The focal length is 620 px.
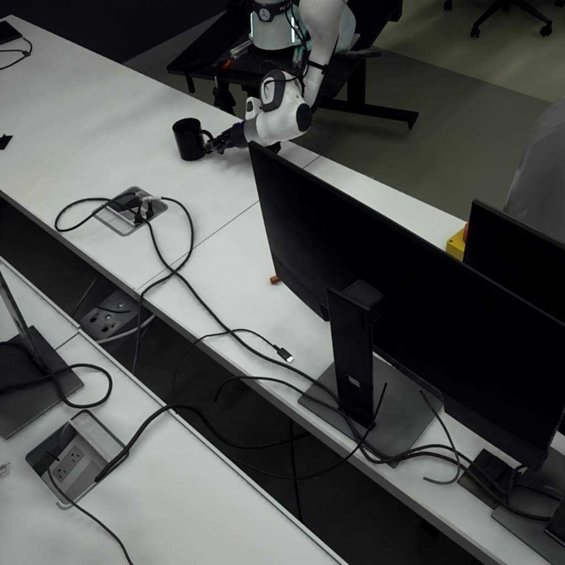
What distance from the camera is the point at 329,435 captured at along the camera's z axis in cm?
115.4

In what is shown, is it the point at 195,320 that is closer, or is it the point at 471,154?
the point at 195,320

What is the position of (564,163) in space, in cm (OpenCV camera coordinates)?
(62.3, -26.4, 136.4)

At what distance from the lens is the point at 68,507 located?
111.0 cm

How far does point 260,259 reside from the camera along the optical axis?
4.940 ft

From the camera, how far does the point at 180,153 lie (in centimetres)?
180.3

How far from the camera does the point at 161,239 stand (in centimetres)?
158.7

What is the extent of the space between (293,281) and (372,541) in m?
0.945

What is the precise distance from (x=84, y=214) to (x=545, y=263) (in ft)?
4.135

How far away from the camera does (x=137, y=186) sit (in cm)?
174.7

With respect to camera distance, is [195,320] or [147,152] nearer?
[195,320]

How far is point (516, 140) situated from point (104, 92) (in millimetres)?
1941

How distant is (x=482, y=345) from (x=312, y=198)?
333 mm

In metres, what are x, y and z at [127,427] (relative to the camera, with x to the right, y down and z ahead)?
(-0.306, 0.286, 1.213)

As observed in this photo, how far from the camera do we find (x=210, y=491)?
3.638ft

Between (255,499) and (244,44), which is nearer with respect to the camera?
(255,499)

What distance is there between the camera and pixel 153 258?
154.0cm
